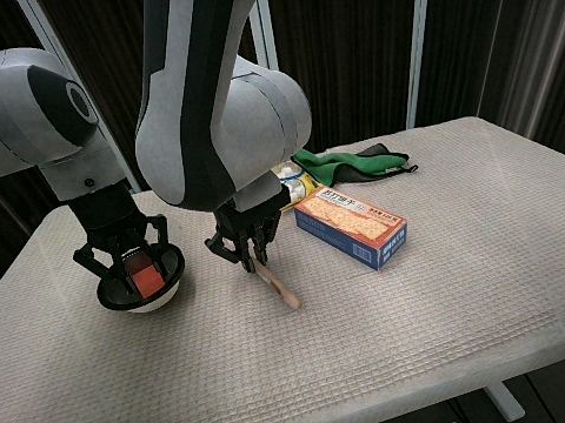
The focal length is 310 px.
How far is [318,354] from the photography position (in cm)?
40.4

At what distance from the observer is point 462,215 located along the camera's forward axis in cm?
57.3

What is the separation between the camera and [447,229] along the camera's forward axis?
0.549m

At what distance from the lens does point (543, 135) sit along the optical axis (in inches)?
39.42

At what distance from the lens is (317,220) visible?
21.94 inches

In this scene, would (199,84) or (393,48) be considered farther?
(393,48)

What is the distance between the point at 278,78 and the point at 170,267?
392 mm

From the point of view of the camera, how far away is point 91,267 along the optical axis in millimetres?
465

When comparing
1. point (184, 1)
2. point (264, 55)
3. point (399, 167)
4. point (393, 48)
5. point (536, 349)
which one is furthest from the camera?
point (393, 48)

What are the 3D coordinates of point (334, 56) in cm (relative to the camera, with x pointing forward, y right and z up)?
(96.9, 16.8, 48.8)

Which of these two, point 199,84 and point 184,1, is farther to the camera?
point 199,84

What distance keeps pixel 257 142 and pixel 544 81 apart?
111.7 centimetres

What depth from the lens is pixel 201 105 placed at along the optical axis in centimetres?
20.6

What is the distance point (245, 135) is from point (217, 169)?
0.041 meters

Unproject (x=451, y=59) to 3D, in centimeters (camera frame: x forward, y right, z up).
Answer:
(99.8, 56.5, 50.8)

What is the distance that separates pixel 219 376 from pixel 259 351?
0.188ft

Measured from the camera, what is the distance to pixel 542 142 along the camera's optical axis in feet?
3.327
